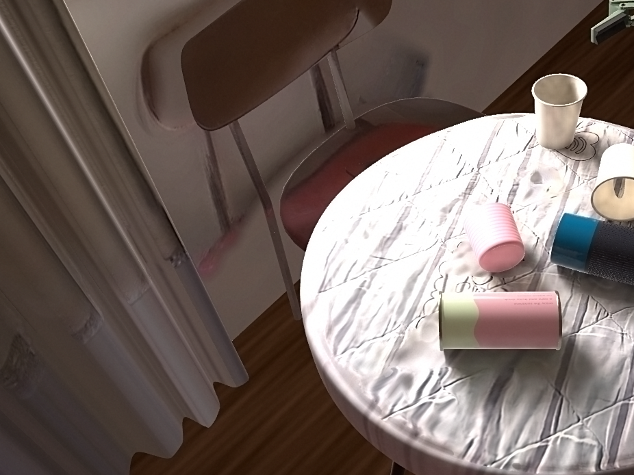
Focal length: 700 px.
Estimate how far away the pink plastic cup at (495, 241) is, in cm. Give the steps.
True span ~ 8.5 cm
Endpoints: (481, 205), (507, 269)
Apparent span = sqrt((507 - 481)**2 + (269 - 205)**2) = 69 px
Distance from the camera = focal length * true span / apparent span = 700 * 8.5 / 69 = 86.2 cm
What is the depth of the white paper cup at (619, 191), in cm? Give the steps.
True span ~ 10.0 cm
Endpoints: (609, 147), (627, 220)
Apparent span = sqrt((627 - 609)**2 + (220 - 147)**2) = 75 px
Distance from the camera = focal length * true span / apparent span = 700 * 10.0 / 75 = 93.3 cm
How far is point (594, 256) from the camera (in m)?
0.79
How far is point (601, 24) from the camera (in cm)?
96.0
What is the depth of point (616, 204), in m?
0.90
